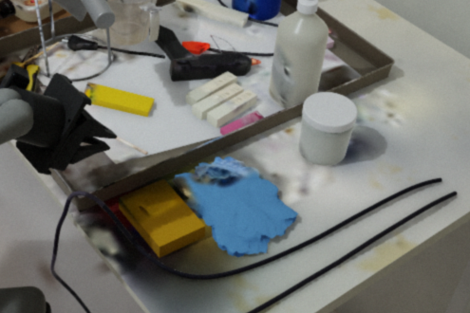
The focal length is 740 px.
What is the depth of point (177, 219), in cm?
98.5
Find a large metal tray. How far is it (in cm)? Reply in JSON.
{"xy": [109, 183], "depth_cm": 105.6}
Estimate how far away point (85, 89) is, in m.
1.183
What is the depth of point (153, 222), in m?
0.980
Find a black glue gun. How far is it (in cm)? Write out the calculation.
Pixel: (201, 68)
Edges: (164, 52), (250, 69)
Size in the image = sqrt((250 - 164)**2 + (69 - 52)**2) = 88 px
Actual size ~ 15.3 cm
Depth = focal length * actual size / size in the image = 740 * 15.3 / 88 = 128.7 cm
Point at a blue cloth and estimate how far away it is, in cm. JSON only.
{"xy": [226, 200], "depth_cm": 102.2}
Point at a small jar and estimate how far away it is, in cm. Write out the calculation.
Pixel: (322, 126)
Edges: (316, 164), (334, 93)
Size in the image = sqrt((334 - 316)**2 + (164 - 93)**2) = 73 px
Actual size ~ 10.8 cm
Depth = focal length * actual size / size in the image = 740 * 10.8 / 73 = 109.5 cm
